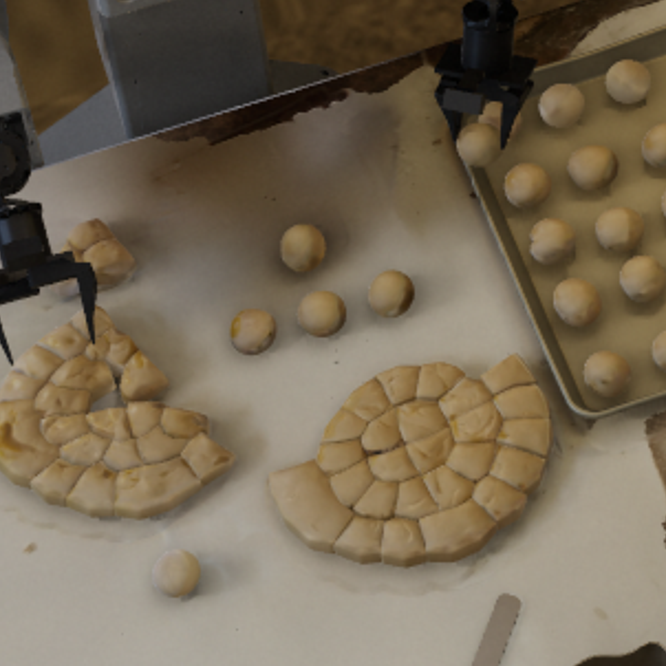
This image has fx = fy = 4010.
Input: How far is it from the surface at [256, 329] over to the tan curved chunk @ [14, 462]? Answer in a sentence.
Output: The Euclidean distance from the surface at [256, 329] to the tan curved chunk @ [14, 462] measures 1.0 ft.
Input: What's the distance to the tan curved chunk @ [14, 462] from the camera position? Answer in a sentence.
Output: From the viewpoint of this photo, the tan curved chunk @ [14, 462] is 14.6 ft away.
Input: From this vantage point, how far off is the surface at [157, 426]? Answer in a sentence.
Output: From the lens, the surface at [157, 426] is about 14.6 ft away.
Input: How far does the camera sit from the surface at [256, 329]? Answer in a sentence.
Output: In this image, the depth of the surface at [256, 329] is roughly 14.8 ft.
Input: Give me the range from the camera to the surface at [340, 409]. Answer in a sentence.
Output: Along the camera's viewing axis, the surface at [340, 409] is 14.6 ft out.
Input: What's the straight distance from the surface at [340, 409] over to the surface at [5, 351]? Answer in a sentence.
Output: Taking depth into account, the surface at [340, 409] and the surface at [5, 351] are 1.2 ft apart.
